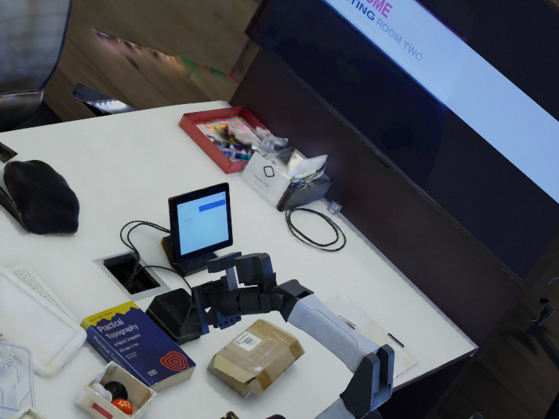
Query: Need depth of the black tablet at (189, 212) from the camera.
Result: Approx. 3.79m
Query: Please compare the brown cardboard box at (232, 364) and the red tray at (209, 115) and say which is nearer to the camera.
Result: The brown cardboard box
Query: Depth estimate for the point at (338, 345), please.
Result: Approx. 2.78m
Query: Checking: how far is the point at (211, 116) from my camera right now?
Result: Approx. 4.57m
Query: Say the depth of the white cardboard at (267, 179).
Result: Approx. 4.34m
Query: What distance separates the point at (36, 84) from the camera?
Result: Approx. 4.44m
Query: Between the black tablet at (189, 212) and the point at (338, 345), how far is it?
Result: Approx. 1.10m
